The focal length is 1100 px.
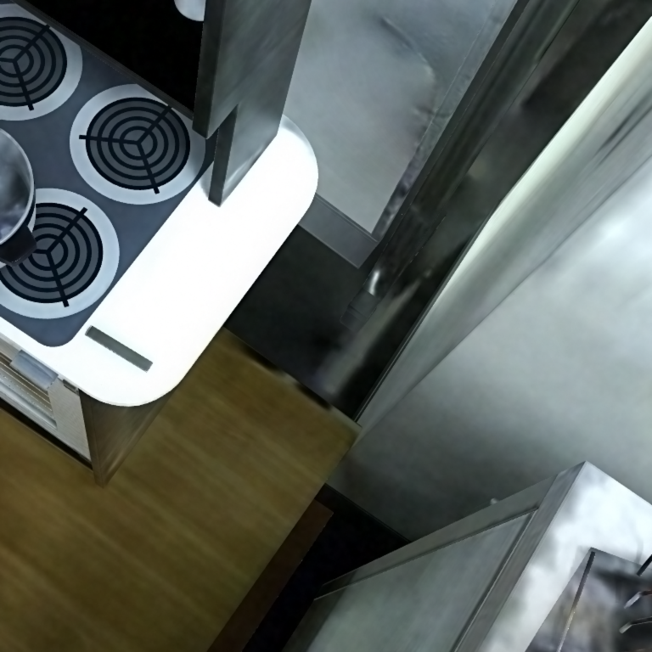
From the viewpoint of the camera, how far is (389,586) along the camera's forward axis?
112.2cm

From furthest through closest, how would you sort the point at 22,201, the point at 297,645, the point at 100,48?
1. the point at 297,645
2. the point at 22,201
3. the point at 100,48

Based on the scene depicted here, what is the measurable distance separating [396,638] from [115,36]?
20.88 inches

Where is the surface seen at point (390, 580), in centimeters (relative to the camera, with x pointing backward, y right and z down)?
(-114.1, 6.7, 26.5)

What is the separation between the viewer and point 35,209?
35.39 inches

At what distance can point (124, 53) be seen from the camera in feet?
2.47

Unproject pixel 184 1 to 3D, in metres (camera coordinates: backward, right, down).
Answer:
(-0.753, -0.097, -0.223)

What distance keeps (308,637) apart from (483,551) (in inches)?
27.39

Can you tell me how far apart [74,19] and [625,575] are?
0.52 m

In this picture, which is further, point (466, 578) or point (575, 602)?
point (466, 578)

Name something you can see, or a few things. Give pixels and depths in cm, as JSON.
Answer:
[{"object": "cabinet", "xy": [424, 607], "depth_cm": 89.6}, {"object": "small grey bar", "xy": [116, 347], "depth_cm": 89.7}]

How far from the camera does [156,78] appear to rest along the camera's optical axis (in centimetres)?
75.2

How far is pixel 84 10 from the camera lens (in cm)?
75.9

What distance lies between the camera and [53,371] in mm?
934

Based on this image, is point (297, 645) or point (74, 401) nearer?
point (74, 401)

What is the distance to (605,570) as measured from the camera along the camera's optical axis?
69.6 cm

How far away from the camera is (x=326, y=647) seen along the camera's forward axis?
1258 millimetres

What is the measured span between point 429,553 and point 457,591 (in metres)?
0.20
